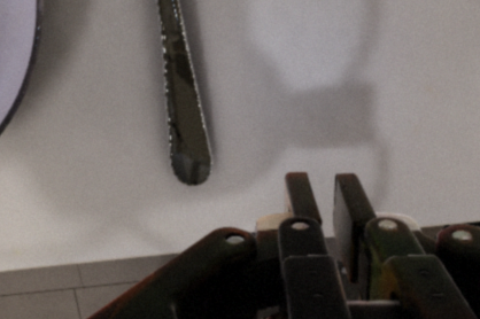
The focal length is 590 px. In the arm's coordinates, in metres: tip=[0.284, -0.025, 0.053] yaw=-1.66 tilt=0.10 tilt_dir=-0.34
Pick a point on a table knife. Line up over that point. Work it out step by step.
Table knife: pixel (182, 92)
Where the gripper would land: (291, 144)
Error right in the picture: about -0.051 m
Error up in the picture: about 0.028 m
Picture right, in the arm's axes = (cos(yaw), sin(yaw)) = (cos(-1.66), sin(-1.66)) = (-0.089, -0.996)
Picture up, in the arm's axes = (-sin(yaw), cos(yaw)) = (0.996, -0.089)
Move = error right * picture right + error up * picture up = -0.051 * (-0.089, -0.996) + 0.028 * (0.996, -0.089) = (0.032, 0.048) m
Target = tip + move = (0.284, -0.025) + (0.032, 0.048) = (0.316, 0.023) m
Length of the move = sqrt(0.032^2 + 0.048^2) = 0.058 m
Lined up to begin with (within 0.02 m)? 0.058 >= 0.02, so no
